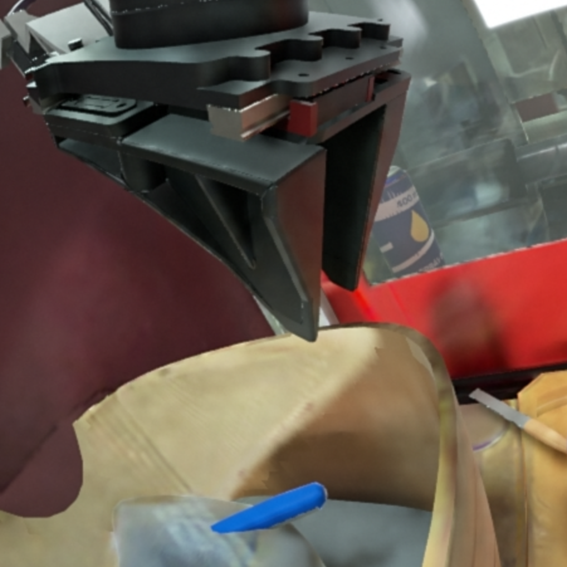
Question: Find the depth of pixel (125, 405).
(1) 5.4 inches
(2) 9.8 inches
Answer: (2)

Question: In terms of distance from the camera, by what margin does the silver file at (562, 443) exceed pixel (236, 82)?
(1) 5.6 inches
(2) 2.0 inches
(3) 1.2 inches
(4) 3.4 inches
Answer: (1)

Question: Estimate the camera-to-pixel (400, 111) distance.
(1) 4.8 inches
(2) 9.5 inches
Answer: (1)

